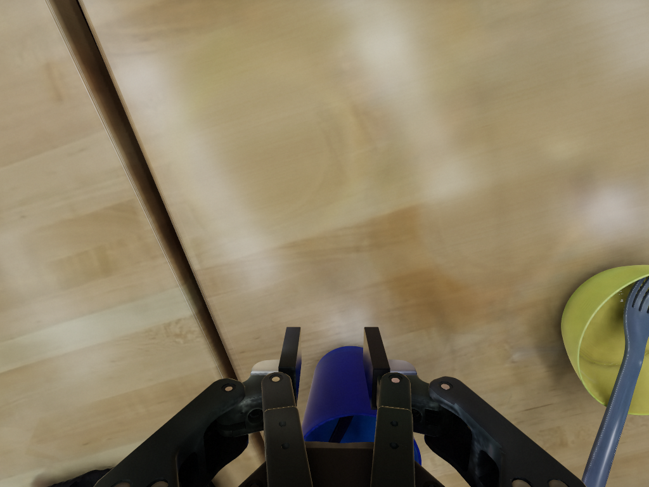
From this vantage point, how far off is the blue-grey fork at (624, 394) in millimeters? Answer in a sentence.
=> From the lens, the blue-grey fork at (624, 394) is about 286 mm away.
From this vantage point, how far off is the surface at (621, 37) in millimeters? Answer in a sentence.
=> From the lens, the surface at (621, 37) is about 264 mm away.
From this vantage point, how far off is the surface at (423, 457) in millimeters? Answer in a sentence.
=> From the lens, the surface at (423, 457) is about 364 mm away.
From this vantage point, how far off is the surface at (634, 413) in millimeters? Answer in a sentence.
=> From the lens, the surface at (634, 413) is about 292 mm away.
From this vantage point, how far off is the surface at (615, 50) in millimeters? Answer in a sentence.
=> From the lens, the surface at (615, 50) is about 266 mm away.
